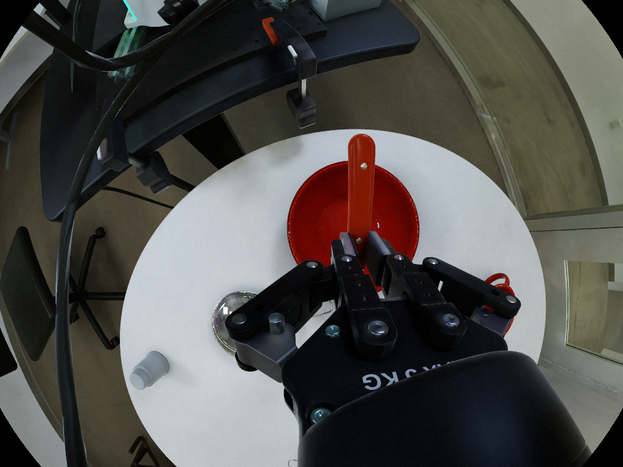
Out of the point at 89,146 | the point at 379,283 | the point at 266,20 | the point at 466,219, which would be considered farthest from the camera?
the point at 466,219

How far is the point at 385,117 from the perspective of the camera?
3.584ft

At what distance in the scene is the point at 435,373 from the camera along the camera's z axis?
0.037 metres

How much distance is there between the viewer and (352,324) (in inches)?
3.08

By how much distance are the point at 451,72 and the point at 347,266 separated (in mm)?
1684

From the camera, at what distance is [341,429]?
1.45 inches

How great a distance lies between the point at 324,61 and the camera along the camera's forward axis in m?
0.230

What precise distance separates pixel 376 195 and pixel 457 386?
1.010ft

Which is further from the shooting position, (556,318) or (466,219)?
(556,318)

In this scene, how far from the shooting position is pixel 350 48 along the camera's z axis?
231 millimetres

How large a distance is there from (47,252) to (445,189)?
206.5 cm

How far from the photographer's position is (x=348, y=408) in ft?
0.132

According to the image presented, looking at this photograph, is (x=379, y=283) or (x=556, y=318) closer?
(x=379, y=283)

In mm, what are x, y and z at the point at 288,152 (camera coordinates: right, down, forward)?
(-33, -115, 338)

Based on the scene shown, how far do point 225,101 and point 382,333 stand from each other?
10.19 inches

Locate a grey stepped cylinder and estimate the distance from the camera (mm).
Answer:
[145,379], 251 mm

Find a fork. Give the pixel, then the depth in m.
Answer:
[360,172], 0.144 m

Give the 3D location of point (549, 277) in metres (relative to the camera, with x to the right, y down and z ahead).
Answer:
(1.381, 0.256, 0.934)

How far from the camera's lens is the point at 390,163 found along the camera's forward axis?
0.347 meters
